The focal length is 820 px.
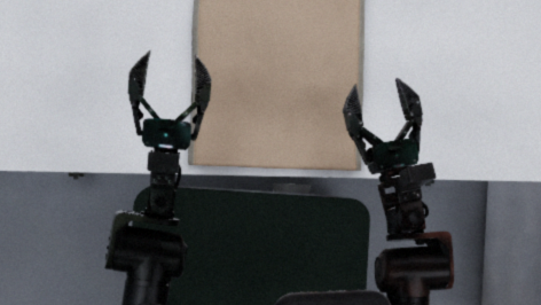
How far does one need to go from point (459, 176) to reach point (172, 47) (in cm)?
62.4

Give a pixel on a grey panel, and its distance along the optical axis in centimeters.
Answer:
(515, 251), 222.6 centimeters

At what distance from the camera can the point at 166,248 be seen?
1.353 meters

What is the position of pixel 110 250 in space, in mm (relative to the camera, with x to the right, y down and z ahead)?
(-260, 160, 1340)

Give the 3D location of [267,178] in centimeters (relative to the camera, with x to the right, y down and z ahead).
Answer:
(-0.8, 7.6, 240.4)

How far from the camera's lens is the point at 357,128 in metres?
1.429

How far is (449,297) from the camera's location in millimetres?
2450

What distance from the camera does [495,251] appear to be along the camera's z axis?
2.366 metres

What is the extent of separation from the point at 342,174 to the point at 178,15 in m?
0.443

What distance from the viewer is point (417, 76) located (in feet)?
5.406

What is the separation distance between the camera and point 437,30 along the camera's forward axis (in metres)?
1.654

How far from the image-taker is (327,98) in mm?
1619

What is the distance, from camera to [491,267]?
2393 millimetres

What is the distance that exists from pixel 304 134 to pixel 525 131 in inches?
18.08
